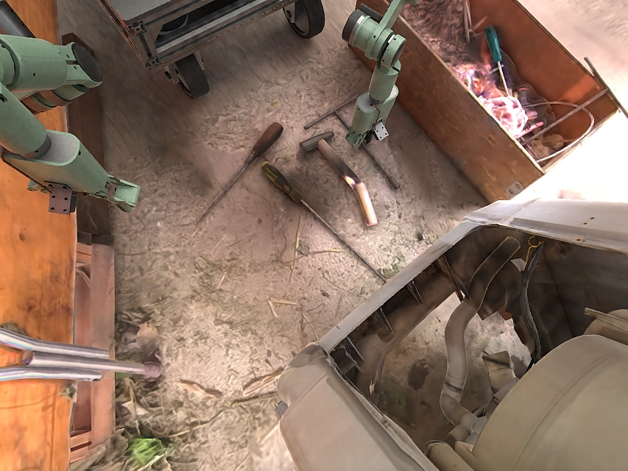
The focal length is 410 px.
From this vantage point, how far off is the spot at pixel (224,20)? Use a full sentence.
From the viewpoint of this photo, the spot at pixel (224,20) is 0.836 m away.
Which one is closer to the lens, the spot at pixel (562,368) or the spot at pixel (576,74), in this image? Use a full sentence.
Between the spot at pixel (576,74) and the spot at pixel (562,368), the nearer to the camera turns out to be the spot at pixel (562,368).
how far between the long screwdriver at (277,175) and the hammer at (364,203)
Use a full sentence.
A straight line from the long screwdriver at (277,175) to the hammer at (364,203) would be 0.220 m long.
